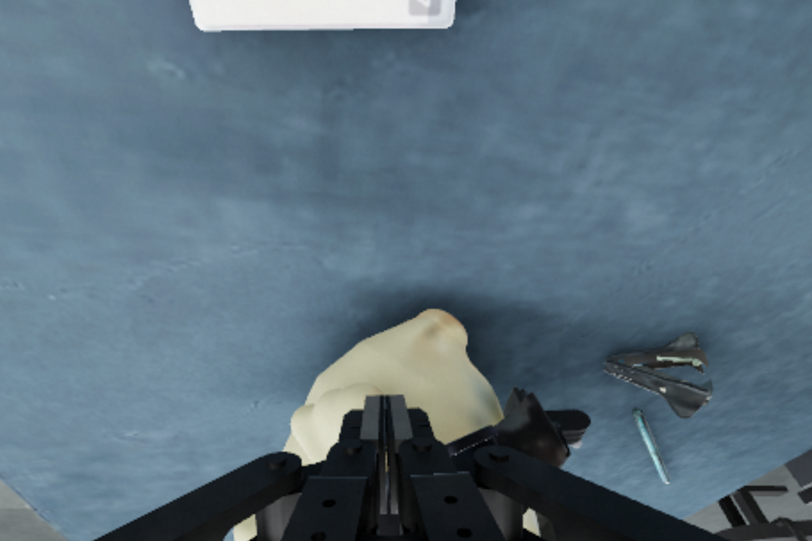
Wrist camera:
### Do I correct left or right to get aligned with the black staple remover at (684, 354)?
I'm going with right.

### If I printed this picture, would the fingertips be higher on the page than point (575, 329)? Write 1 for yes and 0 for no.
0.

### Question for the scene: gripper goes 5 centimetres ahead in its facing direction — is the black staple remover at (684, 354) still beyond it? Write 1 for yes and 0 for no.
1

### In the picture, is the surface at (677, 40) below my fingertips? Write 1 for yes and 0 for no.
0.

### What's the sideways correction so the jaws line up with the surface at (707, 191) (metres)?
Around 0.15 metres right.

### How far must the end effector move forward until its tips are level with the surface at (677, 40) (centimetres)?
About 2 centimetres, forward only.

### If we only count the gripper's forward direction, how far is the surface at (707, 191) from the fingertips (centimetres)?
Approximately 6 centimetres.

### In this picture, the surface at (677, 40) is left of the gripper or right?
Hmm, right.

